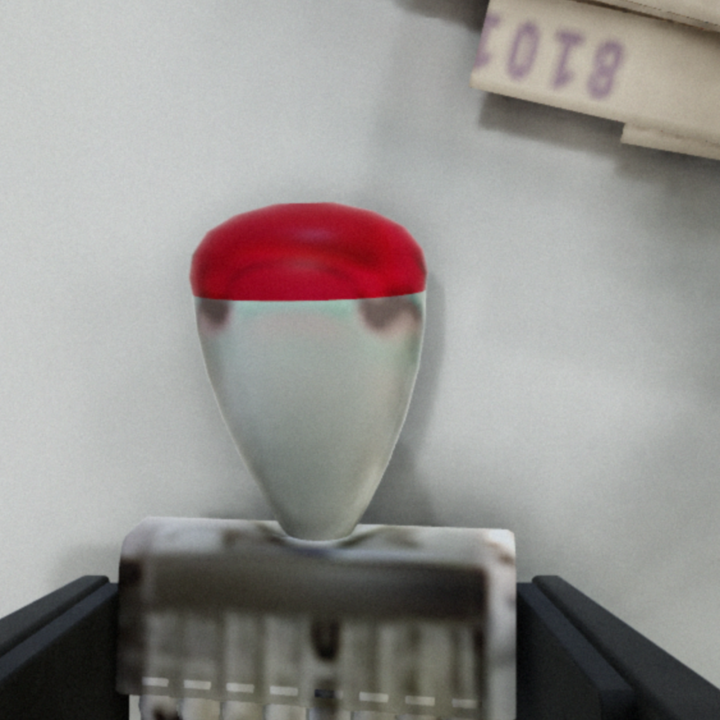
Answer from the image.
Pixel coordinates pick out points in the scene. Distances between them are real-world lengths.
the spot at pixel (601, 643) to the spot at pixel (14, 434) dist:
4in
extra camera distance the spot at pixel (14, 434) compared to the spot at pixel (601, 643):
2in
viewer distance to the spot at pixel (567, 218):
4in
